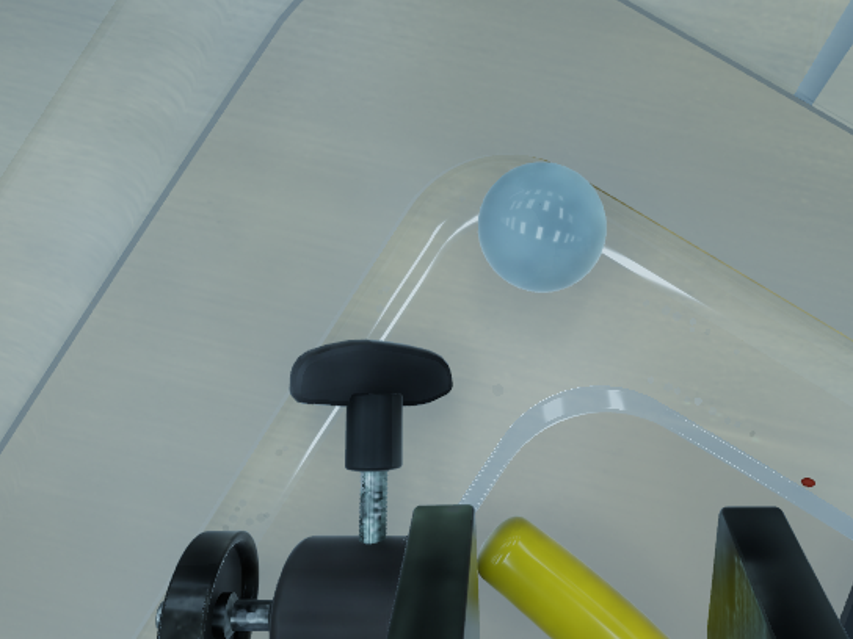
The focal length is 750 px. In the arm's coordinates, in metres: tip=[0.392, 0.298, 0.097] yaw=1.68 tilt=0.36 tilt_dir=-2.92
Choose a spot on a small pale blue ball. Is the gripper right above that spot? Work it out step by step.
Small pale blue ball: pixel (532, 213)
Going straight down, the gripper lands at: (581, 462)
Error right in the picture ≈ -0.009 m
Error up in the picture ≈ 0.048 m
Picture right, in the arm's axes = (cos(yaw), sin(yaw)) = (cos(1.68), sin(1.68)) = (-0.109, 0.994)
Picture up, in the arm's axes = (-sin(yaw), cos(yaw)) = (-0.994, -0.109)
Move = error right * picture right + error up * picture up = -0.009 * (-0.109, 0.994) + 0.048 * (-0.994, -0.109) = (-0.047, -0.014) m
Target = tip + move = (0.392, 0.298) + (-0.047, -0.014) = (0.345, 0.284) m
Distance to move = sqrt((-0.047)^2 + (-0.014)^2) = 0.049 m
Lined up (within 0.02 m)? 0.049 >= 0.02, so no
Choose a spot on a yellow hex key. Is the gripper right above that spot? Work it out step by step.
Yellow hex key: pixel (563, 603)
Going straight down, the gripper lands at: (581, 462)
Error right in the picture ≈ -0.003 m
Error up in the picture ≈ -0.022 m
Picture right, in the arm's axes = (cos(yaw), sin(yaw)) = (cos(1.68), sin(1.68)) = (-0.109, 0.994)
Picture up, in the arm's axes = (-sin(yaw), cos(yaw)) = (-0.994, -0.109)
Move = error right * picture right + error up * picture up = -0.003 * (-0.109, 0.994) + (-0.022) * (-0.994, -0.109) = (0.022, -0.001) m
Target = tip + move = (0.392, 0.298) + (0.022, -0.001) = (0.414, 0.297) m
Distance to move = sqrt(0.022^2 + (-0.001)^2) = 0.022 m
Lined up (within 0.02 m)? 0.022 >= 0.02, so no
